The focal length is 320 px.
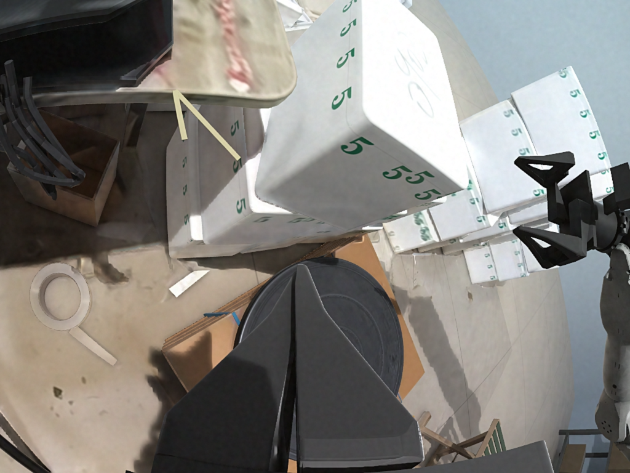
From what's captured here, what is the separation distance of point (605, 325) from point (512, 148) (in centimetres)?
46.9

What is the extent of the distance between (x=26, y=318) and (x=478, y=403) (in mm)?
1610

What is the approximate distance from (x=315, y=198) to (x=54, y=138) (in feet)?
0.799

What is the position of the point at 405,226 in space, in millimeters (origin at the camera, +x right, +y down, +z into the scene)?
(277, -31, 941)

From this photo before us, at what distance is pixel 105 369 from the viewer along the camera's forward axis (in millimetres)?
462

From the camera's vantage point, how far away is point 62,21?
3.63 inches

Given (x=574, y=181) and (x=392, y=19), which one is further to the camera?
(x=574, y=181)

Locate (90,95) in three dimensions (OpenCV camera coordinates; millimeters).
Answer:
(-144, -90, 153)

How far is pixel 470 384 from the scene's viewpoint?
3.788ft

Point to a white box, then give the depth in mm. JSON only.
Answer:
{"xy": [336, 141], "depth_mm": 234}

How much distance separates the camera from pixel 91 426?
411 millimetres

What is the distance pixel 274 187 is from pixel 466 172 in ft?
0.620

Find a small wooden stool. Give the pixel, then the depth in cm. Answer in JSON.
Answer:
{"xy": [422, 420], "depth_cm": 89.8}

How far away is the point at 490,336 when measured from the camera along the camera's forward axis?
1340 mm

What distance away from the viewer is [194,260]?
62.4 cm

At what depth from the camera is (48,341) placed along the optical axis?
0.408 m

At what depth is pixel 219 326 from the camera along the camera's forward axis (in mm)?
465

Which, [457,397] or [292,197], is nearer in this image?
[292,197]

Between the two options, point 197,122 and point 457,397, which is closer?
point 197,122
